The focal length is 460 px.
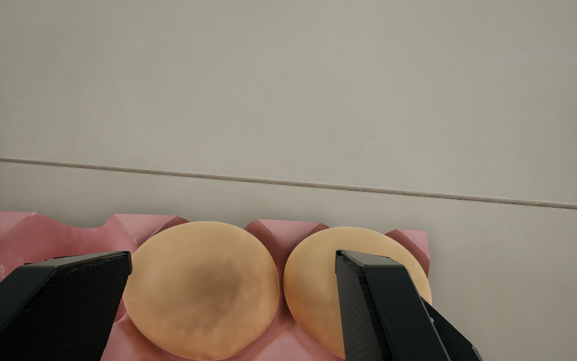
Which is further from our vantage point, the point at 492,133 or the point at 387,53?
the point at 387,53

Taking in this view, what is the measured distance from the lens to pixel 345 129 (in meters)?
0.225

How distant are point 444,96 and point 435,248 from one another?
8.6 cm

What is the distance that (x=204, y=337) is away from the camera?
0.403 feet

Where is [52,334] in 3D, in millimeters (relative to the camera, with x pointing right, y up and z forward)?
(-38, -25, 73)

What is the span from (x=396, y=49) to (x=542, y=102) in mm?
79

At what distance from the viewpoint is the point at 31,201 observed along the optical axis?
205mm

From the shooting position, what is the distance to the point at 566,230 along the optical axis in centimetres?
19.4

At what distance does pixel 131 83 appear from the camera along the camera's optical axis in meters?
0.243

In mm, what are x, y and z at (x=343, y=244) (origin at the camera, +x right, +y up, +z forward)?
(15, -18, 129)

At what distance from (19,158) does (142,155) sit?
58mm

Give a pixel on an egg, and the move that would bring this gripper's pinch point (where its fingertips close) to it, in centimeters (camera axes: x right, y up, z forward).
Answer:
(204, 309), offset (-0.9, -1.5, 1.2)

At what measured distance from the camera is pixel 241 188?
208 millimetres

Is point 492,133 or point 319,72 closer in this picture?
point 492,133

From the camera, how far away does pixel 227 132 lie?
225mm

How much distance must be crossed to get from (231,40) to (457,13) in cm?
13.3

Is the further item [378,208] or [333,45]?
[333,45]

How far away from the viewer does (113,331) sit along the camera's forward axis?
0.422 feet
